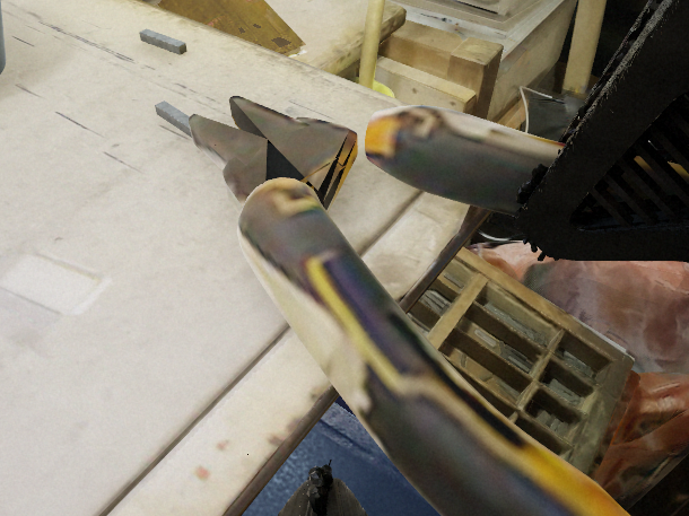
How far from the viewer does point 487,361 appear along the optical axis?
56.1 cm

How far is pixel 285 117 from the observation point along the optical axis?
18.1 centimetres

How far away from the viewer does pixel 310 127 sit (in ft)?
0.58

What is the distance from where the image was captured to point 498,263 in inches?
26.30

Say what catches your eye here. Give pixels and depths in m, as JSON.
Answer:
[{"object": "grey metal bar", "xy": [157, 37], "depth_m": 0.236}]

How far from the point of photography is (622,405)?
55.1 cm

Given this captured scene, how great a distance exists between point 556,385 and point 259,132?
482 mm

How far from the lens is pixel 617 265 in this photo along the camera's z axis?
0.68 metres

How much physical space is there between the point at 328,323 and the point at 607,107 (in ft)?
0.22

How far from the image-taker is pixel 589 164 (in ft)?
0.41

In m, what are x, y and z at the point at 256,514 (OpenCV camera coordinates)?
(-0.062, 0.182, 0.415)

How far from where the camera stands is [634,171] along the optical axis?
0.401ft

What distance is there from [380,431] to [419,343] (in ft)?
0.06

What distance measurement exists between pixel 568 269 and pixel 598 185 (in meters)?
0.62

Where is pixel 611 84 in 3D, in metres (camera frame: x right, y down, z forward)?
(0.049, -0.032, 0.107)

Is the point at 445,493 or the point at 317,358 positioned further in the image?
the point at 317,358

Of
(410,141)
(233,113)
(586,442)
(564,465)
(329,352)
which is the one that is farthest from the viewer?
(586,442)

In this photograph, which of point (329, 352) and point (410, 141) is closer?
point (329, 352)
